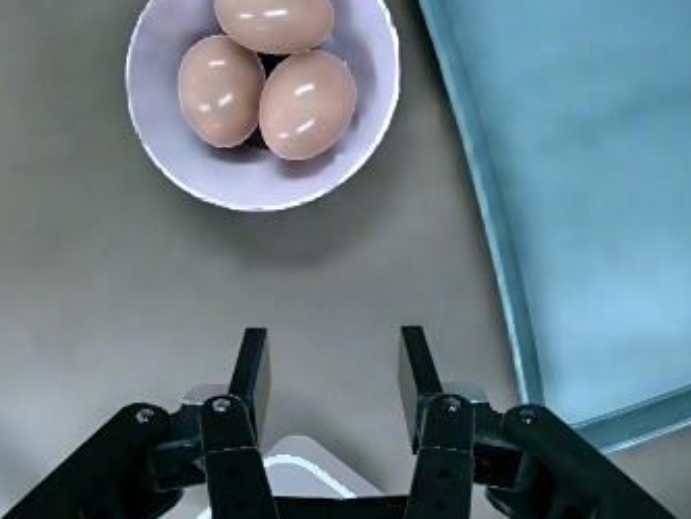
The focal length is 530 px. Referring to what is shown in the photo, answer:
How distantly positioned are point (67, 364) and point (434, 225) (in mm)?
239

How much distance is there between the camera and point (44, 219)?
280 mm

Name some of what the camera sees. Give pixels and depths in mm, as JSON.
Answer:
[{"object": "egg", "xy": [214, 102], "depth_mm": 215}]

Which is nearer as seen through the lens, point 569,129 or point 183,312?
point 569,129

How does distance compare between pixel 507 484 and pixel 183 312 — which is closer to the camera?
pixel 507 484

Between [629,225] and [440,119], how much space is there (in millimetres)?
114

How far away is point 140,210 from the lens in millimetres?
274

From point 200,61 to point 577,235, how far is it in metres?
0.200

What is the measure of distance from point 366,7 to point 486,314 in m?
0.163

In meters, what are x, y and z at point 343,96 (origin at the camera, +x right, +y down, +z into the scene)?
(-0.001, -0.068, 0.215)

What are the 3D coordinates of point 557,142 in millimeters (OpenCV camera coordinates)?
(105, -58, 246)

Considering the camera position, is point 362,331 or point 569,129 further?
point 362,331

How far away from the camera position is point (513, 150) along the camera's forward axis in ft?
0.816

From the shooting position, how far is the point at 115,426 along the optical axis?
4.37 inches

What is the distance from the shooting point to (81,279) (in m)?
0.286

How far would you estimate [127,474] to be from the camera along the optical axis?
0.120m

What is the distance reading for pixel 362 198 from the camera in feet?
0.864

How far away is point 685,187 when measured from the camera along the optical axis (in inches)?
9.60
